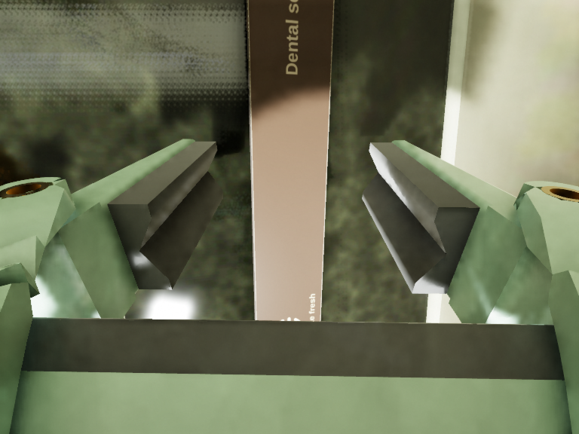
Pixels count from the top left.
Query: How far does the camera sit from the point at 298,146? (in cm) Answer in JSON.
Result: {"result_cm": 10.6}
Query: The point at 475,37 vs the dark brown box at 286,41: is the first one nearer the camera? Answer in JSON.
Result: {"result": false}
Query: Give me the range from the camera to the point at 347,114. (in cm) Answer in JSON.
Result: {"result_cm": 12.6}
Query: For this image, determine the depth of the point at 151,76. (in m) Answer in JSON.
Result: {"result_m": 0.108}
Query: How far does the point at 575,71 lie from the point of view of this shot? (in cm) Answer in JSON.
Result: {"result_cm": 8.5}
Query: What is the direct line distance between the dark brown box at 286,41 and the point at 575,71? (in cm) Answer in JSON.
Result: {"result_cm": 9.5}
